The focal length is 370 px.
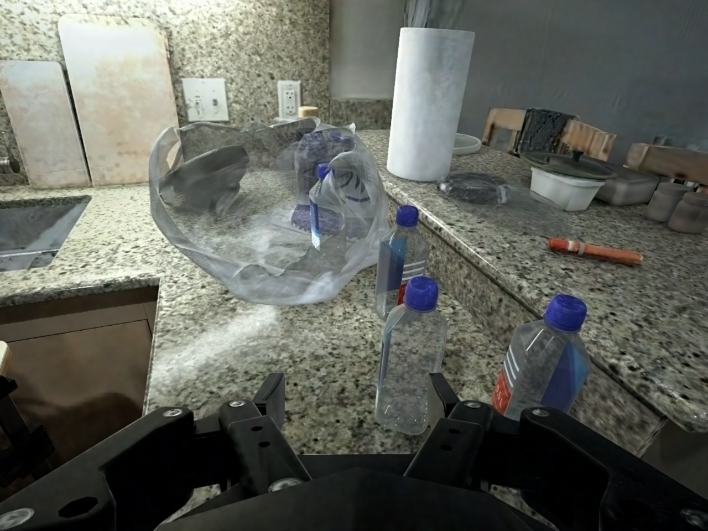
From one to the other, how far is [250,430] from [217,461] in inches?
1.28

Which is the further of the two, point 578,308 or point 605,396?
point 605,396

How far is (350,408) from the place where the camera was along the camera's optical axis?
1.446 feet

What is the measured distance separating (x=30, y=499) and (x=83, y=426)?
0.937 meters

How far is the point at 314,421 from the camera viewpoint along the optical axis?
42.4cm

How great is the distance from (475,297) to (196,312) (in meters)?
0.440

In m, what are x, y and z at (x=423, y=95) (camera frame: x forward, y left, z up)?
(0.742, -0.138, 0.338)

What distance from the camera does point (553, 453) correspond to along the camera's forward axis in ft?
0.359

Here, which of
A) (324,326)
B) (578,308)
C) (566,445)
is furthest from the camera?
(324,326)

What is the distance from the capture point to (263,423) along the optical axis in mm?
97

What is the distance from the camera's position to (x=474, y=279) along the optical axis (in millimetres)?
588

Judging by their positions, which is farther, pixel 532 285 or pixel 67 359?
pixel 67 359

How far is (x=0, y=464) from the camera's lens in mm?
444

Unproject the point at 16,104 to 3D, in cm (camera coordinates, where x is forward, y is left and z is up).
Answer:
(92.1, 83.3, 39.7)

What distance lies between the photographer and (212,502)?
0.251 feet

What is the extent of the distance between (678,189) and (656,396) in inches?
19.84

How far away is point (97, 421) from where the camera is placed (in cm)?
80.2
